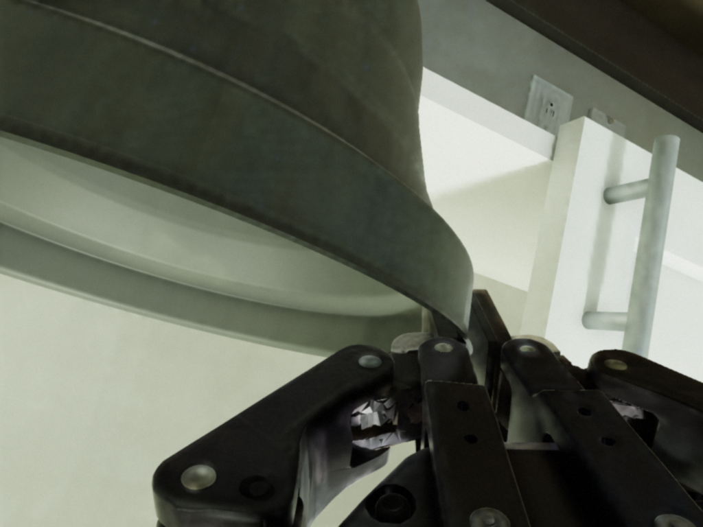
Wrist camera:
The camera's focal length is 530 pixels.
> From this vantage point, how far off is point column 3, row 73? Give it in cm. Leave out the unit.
7
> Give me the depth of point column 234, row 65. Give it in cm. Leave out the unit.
10
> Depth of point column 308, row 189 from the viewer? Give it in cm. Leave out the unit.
9
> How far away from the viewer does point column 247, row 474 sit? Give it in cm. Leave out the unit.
9
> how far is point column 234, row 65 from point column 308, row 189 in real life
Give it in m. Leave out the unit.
0.03
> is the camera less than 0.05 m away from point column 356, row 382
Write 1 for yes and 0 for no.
0
